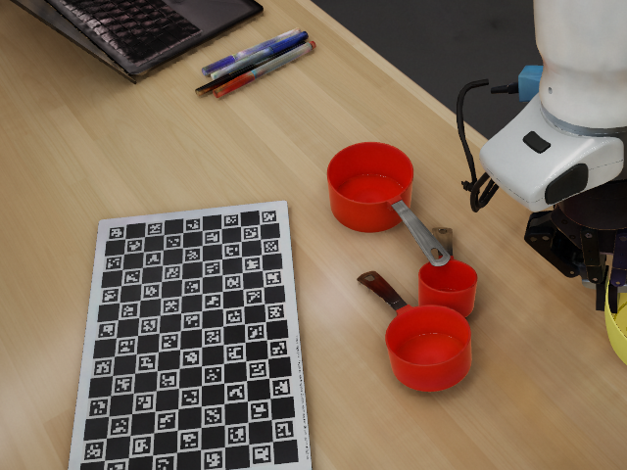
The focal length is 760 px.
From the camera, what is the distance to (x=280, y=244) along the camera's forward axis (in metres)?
0.766

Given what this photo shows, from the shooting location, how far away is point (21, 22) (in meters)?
1.062

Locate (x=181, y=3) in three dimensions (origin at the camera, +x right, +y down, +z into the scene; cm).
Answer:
(-18.2, -32.0, 104.9)

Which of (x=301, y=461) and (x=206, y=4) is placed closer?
(x=301, y=461)

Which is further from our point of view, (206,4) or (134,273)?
(206,4)

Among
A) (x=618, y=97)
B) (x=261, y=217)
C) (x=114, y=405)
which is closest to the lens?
(x=618, y=97)

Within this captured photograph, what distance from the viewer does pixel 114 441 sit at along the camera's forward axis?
0.640m

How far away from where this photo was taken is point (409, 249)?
2.496 feet

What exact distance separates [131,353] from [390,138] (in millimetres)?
376

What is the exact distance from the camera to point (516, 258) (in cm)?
74.5

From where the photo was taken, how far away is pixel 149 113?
920mm

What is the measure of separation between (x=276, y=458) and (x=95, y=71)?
23.13 inches

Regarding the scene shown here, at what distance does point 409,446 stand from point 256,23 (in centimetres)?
62.9

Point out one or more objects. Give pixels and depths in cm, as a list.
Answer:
- red measuring cup (419, 352): 67.7 cm
- marker (302, 49): 96.5 cm
- pen (247, 53): 96.8 cm

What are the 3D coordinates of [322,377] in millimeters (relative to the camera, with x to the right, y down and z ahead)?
(8, 127, 674)

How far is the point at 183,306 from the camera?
2.375 feet

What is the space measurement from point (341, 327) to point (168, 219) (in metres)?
0.223

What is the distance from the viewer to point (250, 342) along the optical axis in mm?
694
